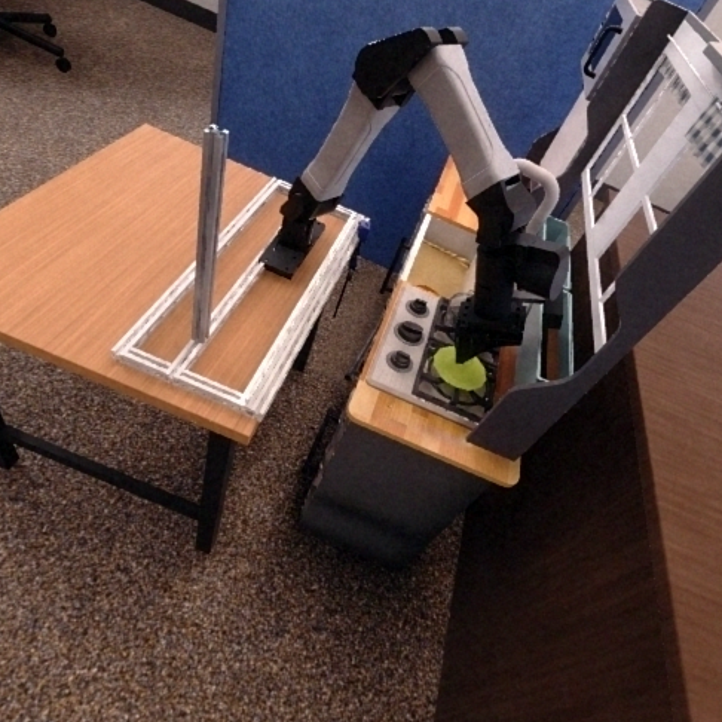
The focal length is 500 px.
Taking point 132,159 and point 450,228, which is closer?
point 132,159

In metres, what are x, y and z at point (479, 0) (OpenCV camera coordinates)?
(0.301, -0.921, 1.318)

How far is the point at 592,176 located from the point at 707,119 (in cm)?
93.0

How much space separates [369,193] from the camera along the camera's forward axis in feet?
5.714

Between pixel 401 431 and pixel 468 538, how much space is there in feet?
1.975

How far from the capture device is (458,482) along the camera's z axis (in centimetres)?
87.8

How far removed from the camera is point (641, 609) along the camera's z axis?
23.67 inches

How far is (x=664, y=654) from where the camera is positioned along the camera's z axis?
1.716ft

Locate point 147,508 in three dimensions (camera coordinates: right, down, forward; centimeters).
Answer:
(-48.1, 33.5, 109.9)

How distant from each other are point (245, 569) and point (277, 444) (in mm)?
332

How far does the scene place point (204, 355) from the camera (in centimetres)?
76.0

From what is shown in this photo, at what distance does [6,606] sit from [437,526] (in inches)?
32.82

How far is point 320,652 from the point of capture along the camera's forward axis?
101.1 centimetres

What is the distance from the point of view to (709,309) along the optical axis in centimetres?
102.8

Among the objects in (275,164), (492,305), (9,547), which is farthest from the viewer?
(275,164)

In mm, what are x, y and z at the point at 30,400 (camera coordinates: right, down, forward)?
(-801, 97, 1184)

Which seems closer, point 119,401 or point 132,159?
point 132,159

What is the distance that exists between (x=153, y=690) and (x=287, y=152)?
156.5 centimetres

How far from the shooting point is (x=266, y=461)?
126.5cm

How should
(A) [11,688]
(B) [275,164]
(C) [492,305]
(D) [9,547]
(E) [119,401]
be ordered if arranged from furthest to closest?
(B) [275,164] > (E) [119,401] > (D) [9,547] > (A) [11,688] > (C) [492,305]

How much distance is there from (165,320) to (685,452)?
0.798 metres

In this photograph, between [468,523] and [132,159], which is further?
[468,523]

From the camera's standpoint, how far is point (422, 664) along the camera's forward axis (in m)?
1.055
